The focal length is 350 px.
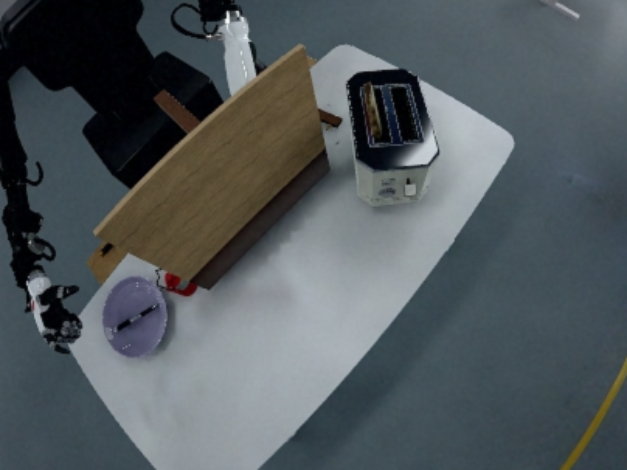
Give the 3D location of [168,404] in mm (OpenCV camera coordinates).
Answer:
(-330, 386, 682)

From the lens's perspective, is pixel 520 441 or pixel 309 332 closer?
pixel 309 332

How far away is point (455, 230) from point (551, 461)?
126.9 centimetres

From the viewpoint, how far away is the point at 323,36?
1.96m

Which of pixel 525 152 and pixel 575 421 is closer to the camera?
pixel 575 421

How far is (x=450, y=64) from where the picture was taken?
1.75 meters

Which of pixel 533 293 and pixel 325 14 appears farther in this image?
pixel 325 14

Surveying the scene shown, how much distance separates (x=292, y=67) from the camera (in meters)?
0.47

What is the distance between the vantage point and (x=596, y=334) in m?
1.17

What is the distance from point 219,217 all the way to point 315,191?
271mm

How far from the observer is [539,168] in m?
1.47

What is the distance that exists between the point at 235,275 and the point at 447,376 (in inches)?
38.99

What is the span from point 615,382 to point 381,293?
1.42 meters

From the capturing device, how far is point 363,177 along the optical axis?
64.4 centimetres

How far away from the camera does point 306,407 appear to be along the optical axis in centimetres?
64.7

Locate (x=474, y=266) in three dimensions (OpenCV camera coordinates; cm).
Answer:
(68.7, 13.8, 138.1)

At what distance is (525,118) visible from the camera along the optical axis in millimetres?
1573
